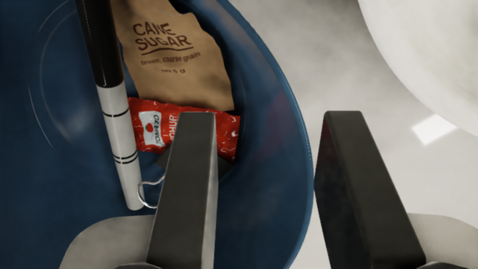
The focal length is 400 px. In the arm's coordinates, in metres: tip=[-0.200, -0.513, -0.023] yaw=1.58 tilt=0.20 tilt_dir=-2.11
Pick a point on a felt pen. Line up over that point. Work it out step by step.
Felt pen: pixel (131, 171)
Spot straight below the gripper: (280, 86)
Gap right in the image ≈ -0.075 m
Gap up in the image ≈ -0.067 m
Image right, in the arm's axes = (cos(yaw), sin(yaw)) = (cos(1.58), sin(1.58)) = (-0.009, 1.000)
Image up, in the arm's axes = (-sin(yaw), cos(yaw)) = (-1.000, -0.009)
Move = gap right × image right + gap up × image up = -0.075 × (-0.009, 1.000) + (-0.067) × (-1.000, -0.009) = (0.068, -0.074) m
Goal = tip + move = (-0.200, -0.513) + (0.068, -0.074) = (-0.132, -0.587) m
Distance to move = √(0.068² + (-0.074)²) = 0.100 m
Lined up before moving (within 0.02 m)? 0.100 ≥ 0.02, so no
